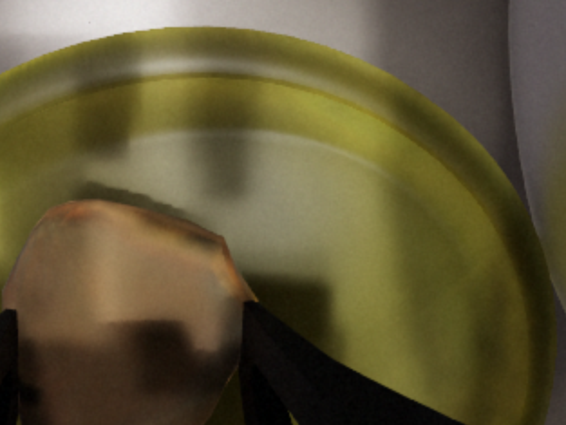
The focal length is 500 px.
From the lens, the point at (x=22, y=208) is about 5 inches away.
From the look of it, the point at (x=49, y=377) is 4 inches from the camera.
Along the camera's viewing axis, the point at (x=330, y=266) is 6 inches out.
The direct distance between the point at (x=129, y=167) and the point at (x=136, y=297) works out to 2 inches.
The point at (x=136, y=297) sits 4 inches from the camera.
From the camera's viewpoint, the closer of the point at (x=129, y=167) and the point at (x=297, y=404) is the point at (x=297, y=404).
A straight line from the point at (x=523, y=398) to the point at (x=49, y=377) would be 6 inches long.
The point at (x=523, y=398) is at a depth of 6 inches.
